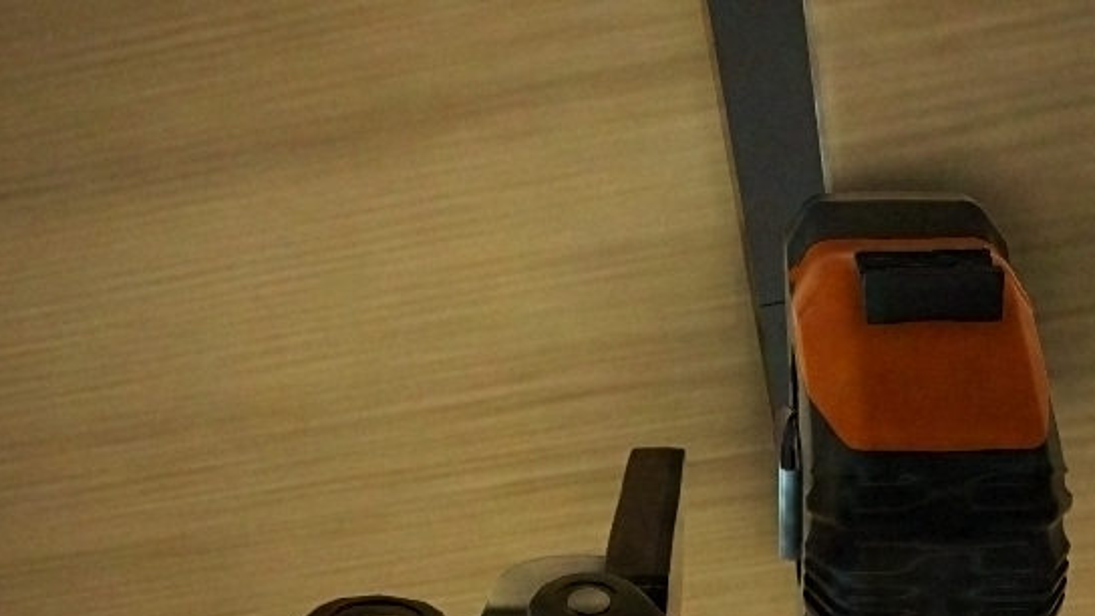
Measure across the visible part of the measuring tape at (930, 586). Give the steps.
Real size ≈ 4.0 cm
Opposite edges: (779, 498), (1064, 482)
Size in pixels = √((1064 − 779)² + (498 − 482)²) = 285 px
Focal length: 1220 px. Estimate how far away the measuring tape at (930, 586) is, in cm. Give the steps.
Distance from the camera = focal length × real size ÷ size in pixels = 1220 × 4.0 ÷ 285 = 17.1 cm
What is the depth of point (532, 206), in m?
0.210
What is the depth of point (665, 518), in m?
0.139
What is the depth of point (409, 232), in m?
0.212
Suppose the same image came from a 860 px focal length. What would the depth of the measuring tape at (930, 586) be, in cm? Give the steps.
Distance from the camera = focal length × real size ÷ size in pixels = 860 × 4.0 ÷ 285 = 12.1 cm
